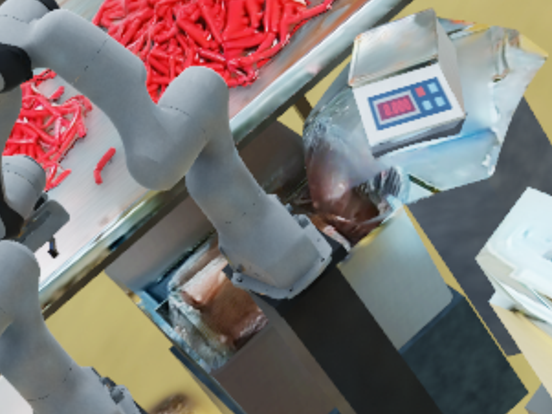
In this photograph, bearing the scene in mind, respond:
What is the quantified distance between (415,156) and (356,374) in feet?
1.592

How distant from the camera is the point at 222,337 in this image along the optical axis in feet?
12.315

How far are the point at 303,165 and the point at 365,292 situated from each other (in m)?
0.447

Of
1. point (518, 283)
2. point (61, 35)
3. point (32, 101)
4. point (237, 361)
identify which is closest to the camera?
point (518, 283)

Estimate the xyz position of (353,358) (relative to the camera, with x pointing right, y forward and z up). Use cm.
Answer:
(14.7, 349.0, -28.9)

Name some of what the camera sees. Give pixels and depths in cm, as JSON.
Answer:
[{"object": "digital scale", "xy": [404, 87], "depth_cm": 364.3}]

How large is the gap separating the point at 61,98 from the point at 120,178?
1.505 ft

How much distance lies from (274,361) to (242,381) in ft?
0.248

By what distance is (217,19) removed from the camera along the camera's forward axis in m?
3.954

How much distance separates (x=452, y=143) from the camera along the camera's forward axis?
367.5 cm

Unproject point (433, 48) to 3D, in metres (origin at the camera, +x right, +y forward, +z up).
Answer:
(0.312, 3.617, 0.314)

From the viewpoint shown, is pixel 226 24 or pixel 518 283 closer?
pixel 518 283

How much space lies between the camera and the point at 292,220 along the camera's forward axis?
3304 millimetres

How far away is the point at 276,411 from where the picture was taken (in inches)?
145.75

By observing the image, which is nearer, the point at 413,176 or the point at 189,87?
the point at 189,87

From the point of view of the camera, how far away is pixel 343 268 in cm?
364.6

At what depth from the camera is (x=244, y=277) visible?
337.1cm

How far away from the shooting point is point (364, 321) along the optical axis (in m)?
3.475
